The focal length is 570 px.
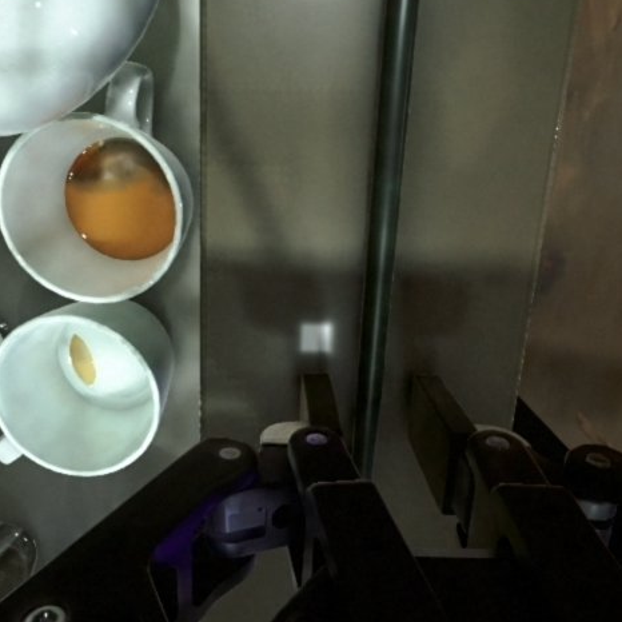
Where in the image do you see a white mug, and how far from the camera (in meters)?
(44, 385), 0.329 meters

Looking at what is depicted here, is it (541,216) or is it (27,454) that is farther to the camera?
(27,454)

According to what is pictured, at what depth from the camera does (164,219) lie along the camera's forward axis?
1.041 feet

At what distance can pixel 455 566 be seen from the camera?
0.091 metres

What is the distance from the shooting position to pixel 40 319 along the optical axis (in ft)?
0.897

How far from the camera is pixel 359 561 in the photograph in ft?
0.261

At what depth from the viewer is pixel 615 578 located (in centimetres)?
8.0

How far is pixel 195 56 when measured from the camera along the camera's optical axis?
0.998 ft

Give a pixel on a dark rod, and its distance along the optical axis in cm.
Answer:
[391,152], 14.1 cm

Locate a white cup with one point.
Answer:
(55, 195)

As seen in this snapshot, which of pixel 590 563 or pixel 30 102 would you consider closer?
pixel 590 563

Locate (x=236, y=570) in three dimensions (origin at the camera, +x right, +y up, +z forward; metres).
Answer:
(-0.015, -0.052, 0.113)

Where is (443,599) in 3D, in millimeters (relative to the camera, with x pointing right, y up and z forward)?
(19, -42, 84)

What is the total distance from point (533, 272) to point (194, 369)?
242 millimetres

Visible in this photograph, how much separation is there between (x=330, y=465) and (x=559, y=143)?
3.614 feet

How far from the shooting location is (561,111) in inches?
5.90

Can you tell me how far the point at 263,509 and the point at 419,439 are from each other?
5.8 cm

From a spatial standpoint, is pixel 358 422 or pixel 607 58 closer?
pixel 358 422

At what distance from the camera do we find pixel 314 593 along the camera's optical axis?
0.083 metres

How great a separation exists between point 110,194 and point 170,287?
2.56 inches
